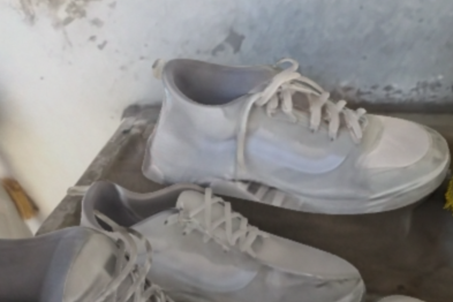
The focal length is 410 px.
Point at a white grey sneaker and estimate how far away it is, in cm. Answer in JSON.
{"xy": [256, 114], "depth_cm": 37.9}
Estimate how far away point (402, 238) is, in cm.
42.2
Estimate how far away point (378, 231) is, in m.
0.43
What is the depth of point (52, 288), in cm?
34.0
